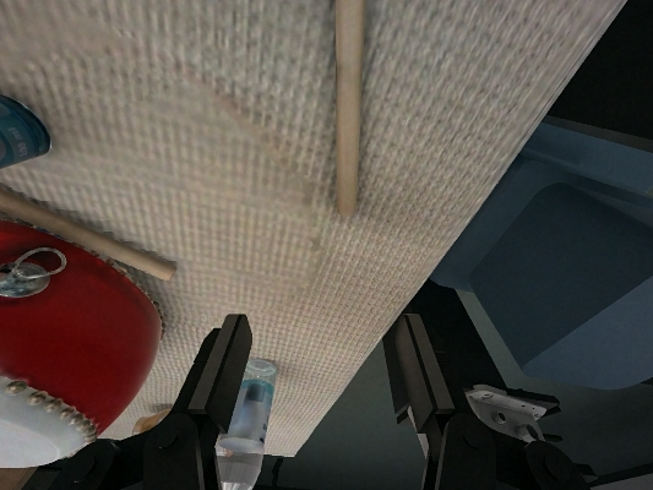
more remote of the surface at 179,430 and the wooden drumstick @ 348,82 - The wooden drumstick @ 348,82.
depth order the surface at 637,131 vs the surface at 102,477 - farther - The surface at 637,131.
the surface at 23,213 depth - 200 millimetres.
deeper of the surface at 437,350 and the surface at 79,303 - The surface at 79,303.
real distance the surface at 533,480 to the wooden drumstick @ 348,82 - 175 millimetres.
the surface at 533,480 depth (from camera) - 61 millimetres.
